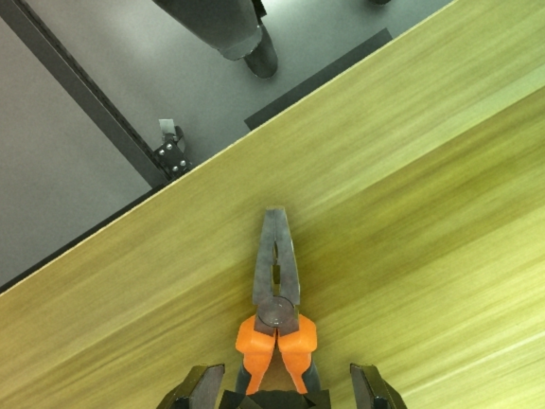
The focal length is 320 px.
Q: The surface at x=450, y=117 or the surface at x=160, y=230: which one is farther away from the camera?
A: Farther: the surface at x=160, y=230
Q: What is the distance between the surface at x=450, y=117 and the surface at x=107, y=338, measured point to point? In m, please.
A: Roughly 0.23 meters.
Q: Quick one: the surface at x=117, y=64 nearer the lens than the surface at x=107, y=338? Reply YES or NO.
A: NO.
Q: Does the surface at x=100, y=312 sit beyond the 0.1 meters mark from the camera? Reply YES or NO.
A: YES.
